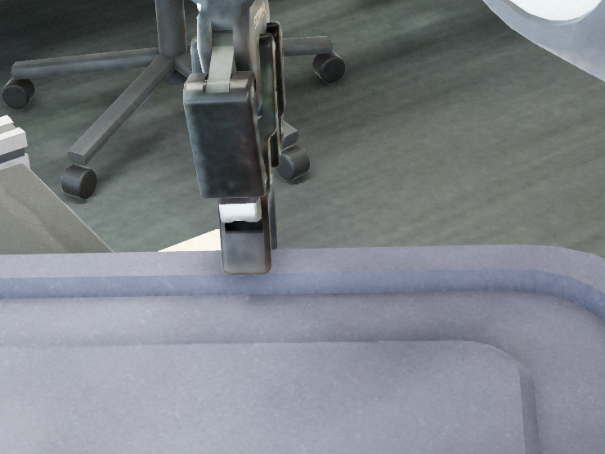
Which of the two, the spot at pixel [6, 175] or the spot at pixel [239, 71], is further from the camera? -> the spot at pixel [6, 175]
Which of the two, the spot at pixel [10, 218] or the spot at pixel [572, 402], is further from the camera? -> the spot at pixel [10, 218]
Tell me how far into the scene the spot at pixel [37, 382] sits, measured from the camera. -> 0.647 m
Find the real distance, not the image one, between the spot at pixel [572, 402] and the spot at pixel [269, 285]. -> 0.150 m
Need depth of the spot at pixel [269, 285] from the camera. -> 0.697 m
